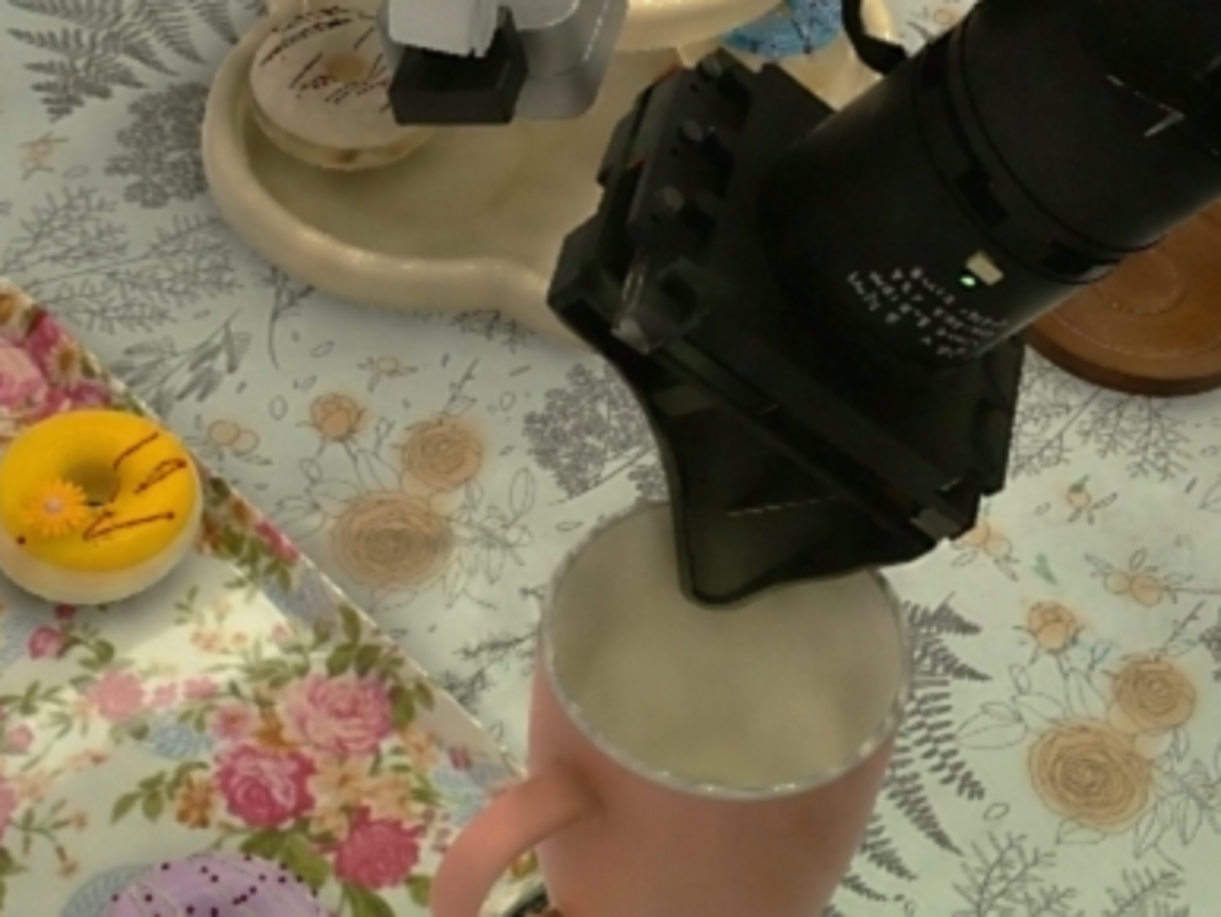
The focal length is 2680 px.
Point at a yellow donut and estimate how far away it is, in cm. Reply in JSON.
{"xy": [39, 466], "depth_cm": 84.6}
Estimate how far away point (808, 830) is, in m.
0.567
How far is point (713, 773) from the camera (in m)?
0.662
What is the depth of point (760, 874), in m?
0.573
